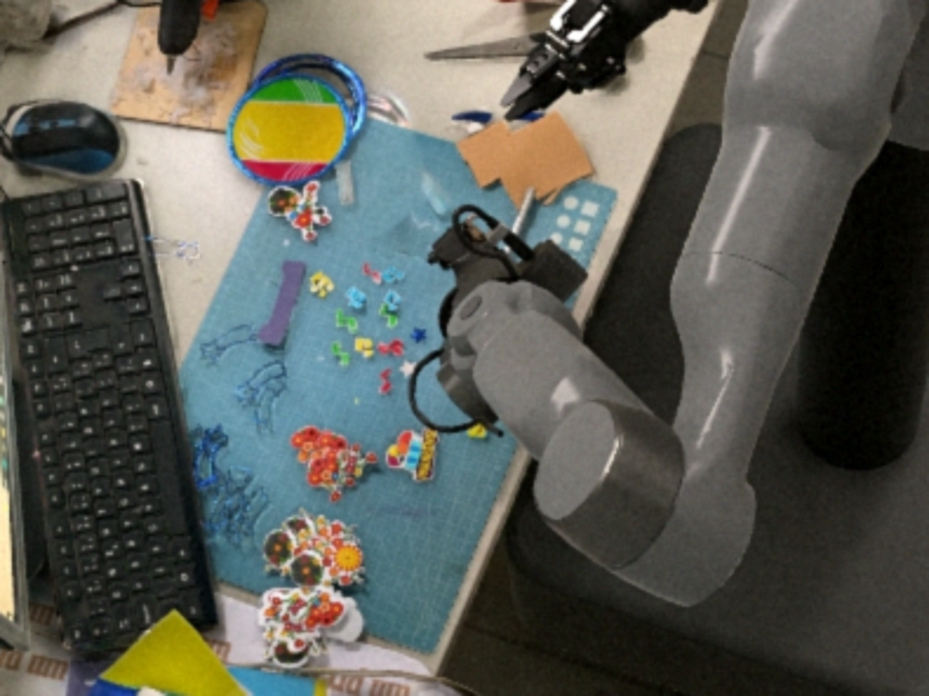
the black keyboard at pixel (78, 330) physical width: 0.13m
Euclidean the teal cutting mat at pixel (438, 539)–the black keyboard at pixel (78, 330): 0.37m
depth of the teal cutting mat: 2.27m
